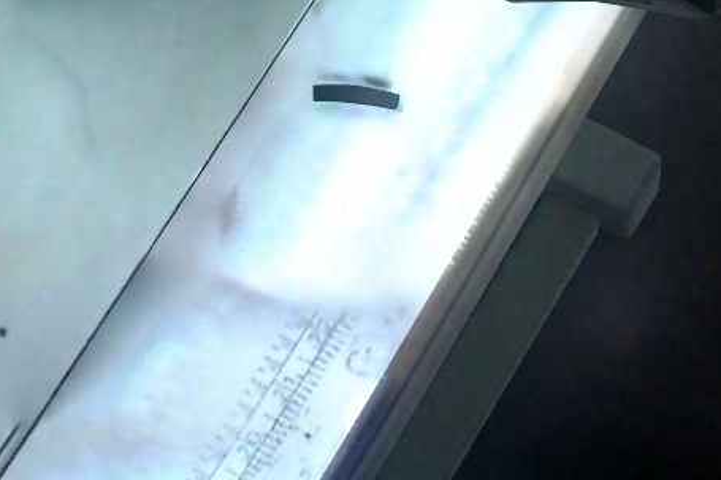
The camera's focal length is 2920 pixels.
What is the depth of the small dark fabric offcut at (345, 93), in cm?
112.8
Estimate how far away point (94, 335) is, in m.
1.082
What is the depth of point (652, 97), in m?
1.945
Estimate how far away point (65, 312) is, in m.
1.085
